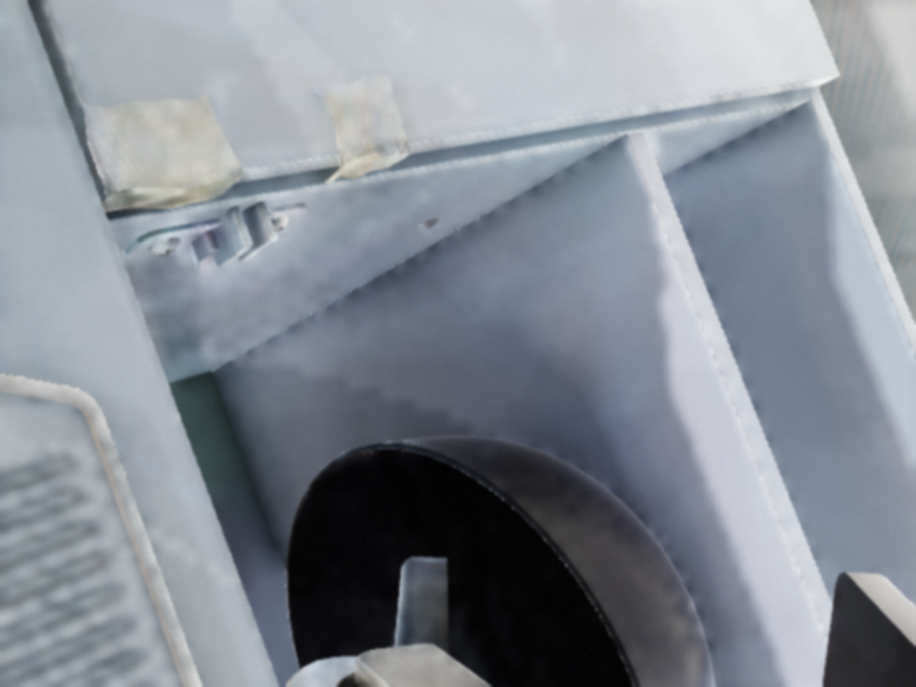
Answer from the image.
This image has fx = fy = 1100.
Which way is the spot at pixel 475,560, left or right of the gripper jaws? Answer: left
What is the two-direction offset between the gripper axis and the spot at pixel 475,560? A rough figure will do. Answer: Shift 1 inch left and 4 inches down.
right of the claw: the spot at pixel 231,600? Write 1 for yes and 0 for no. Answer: 0
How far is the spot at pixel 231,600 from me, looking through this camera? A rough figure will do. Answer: 8 inches.
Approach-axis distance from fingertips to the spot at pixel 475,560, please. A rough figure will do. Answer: That'd be 10 inches.
